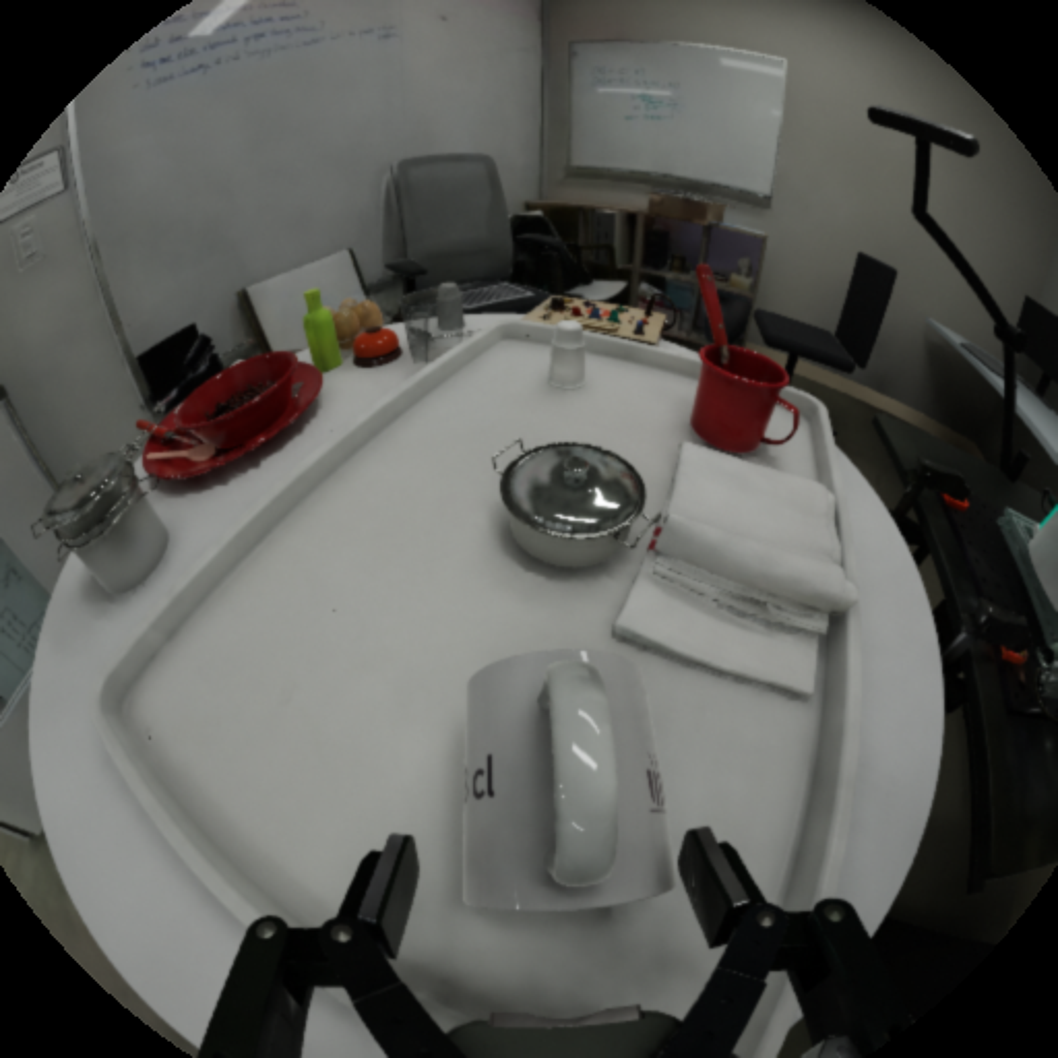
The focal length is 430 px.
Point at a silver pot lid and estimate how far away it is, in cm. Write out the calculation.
Position in the image: (575, 486)
Endpoints: (504, 491), (642, 491)
Size in pixels = 642 - 504 = 138 px
True size ≈ 9.4 cm
Depth = focal length * true size / size in pixels = 430 * 9.4 / 138 = 29.3 cm
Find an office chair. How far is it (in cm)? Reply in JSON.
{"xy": [439, 232], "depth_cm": 140.1}
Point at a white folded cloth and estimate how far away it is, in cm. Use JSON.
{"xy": [763, 556], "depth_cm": 24.5}
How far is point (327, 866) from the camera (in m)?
0.152
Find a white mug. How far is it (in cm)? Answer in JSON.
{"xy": [540, 817], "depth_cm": 11.6}
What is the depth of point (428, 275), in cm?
149.5
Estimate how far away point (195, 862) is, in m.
0.121
